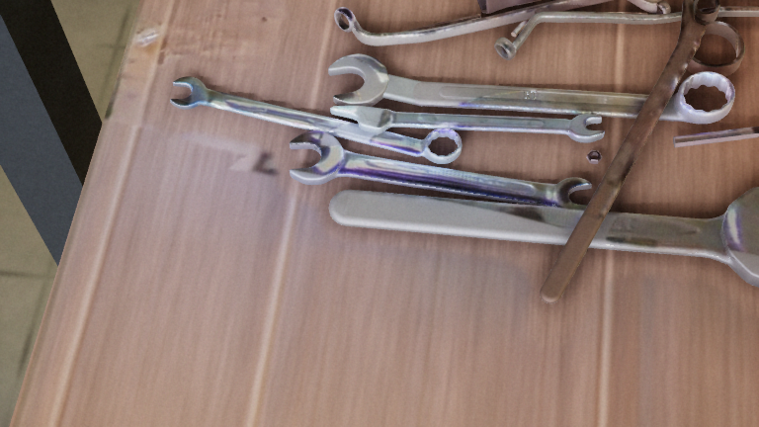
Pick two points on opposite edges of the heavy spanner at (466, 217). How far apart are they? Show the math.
True size ≈ 11.4 cm
Endpoints: (329, 206), (575, 227)
Apparent size = √((575 - 329)² + (227 - 206)²) = 247 px
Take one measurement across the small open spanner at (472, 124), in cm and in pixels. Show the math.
True size ≈ 11.2 cm
Endpoints: (354, 120), (587, 128)
Apparent size = √((587 - 354)² + (128 - 120)²) = 233 px
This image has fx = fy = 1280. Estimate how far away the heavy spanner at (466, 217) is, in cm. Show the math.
Depth = focal length · true size / apparent size = 1280 · 11.4 / 247 = 59.1 cm
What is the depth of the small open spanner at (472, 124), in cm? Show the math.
Depth = focal length · true size / apparent size = 1280 · 11.2 / 233 = 61.5 cm
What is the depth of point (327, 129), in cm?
61.9
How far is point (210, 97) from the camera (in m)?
0.63
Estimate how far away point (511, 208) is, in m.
0.59
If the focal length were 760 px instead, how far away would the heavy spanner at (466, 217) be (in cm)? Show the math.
Depth = focal length · true size / apparent size = 760 · 11.4 / 247 = 35.1 cm
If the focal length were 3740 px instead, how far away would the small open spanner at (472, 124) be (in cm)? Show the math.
Depth = focal length · true size / apparent size = 3740 · 11.2 / 233 = 179.8 cm
